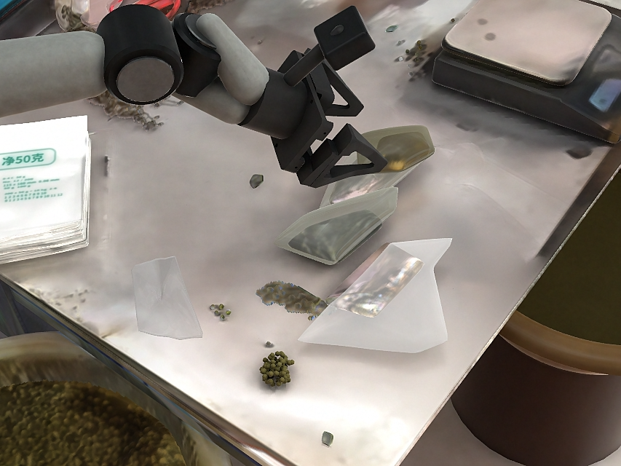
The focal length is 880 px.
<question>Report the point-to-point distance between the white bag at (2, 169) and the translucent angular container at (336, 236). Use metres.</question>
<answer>0.344</answer>
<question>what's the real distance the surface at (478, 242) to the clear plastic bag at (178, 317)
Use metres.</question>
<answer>0.300</answer>
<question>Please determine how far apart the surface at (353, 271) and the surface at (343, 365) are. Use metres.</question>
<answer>0.105</answer>
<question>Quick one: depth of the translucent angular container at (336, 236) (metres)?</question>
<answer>0.832</answer>
